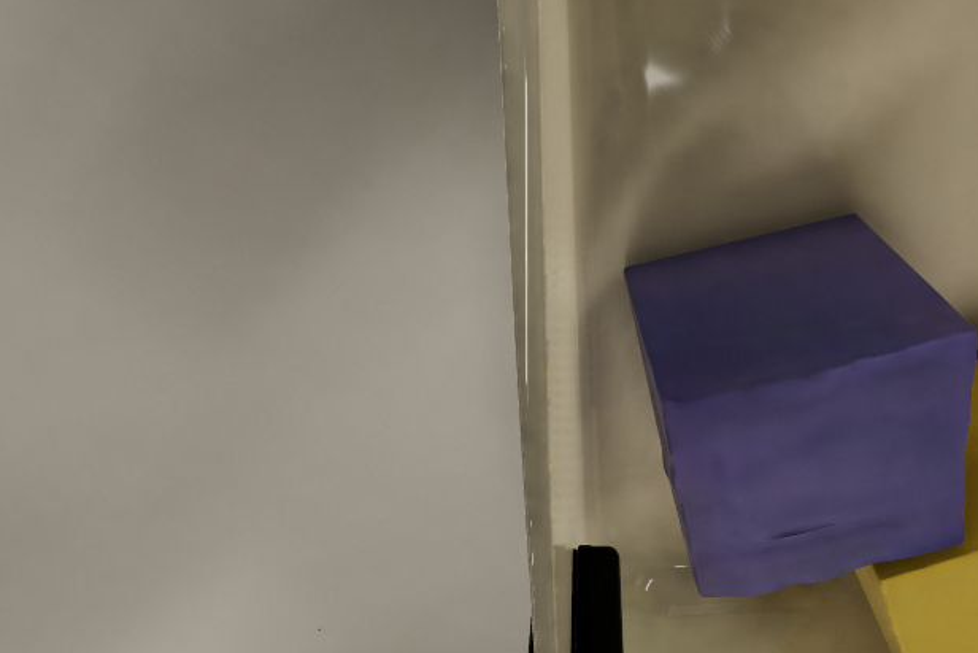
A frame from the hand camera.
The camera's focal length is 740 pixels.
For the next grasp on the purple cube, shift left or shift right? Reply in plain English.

I'd say right.

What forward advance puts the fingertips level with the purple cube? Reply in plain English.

The purple cube: 0.033 metres.

